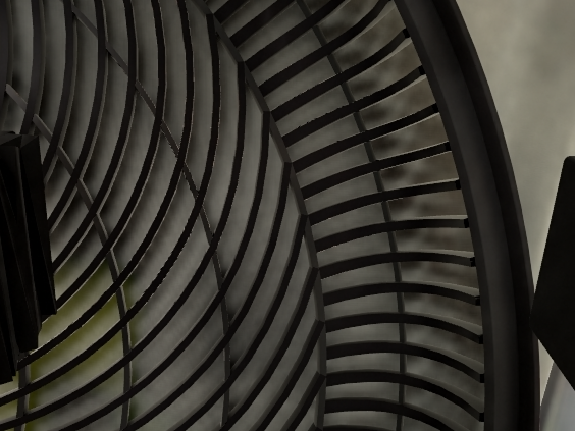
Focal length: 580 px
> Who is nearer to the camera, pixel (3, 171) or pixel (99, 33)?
Pixel (3, 171)
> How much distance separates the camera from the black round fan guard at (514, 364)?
16.4 cm
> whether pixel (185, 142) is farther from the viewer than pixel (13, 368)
Yep
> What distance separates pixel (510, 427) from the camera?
16.4 cm
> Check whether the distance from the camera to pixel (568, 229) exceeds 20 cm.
Nope
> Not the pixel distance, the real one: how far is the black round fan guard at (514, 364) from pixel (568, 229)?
9.9 cm
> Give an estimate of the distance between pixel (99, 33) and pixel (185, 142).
4.5 cm
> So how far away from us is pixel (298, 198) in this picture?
19.9 cm
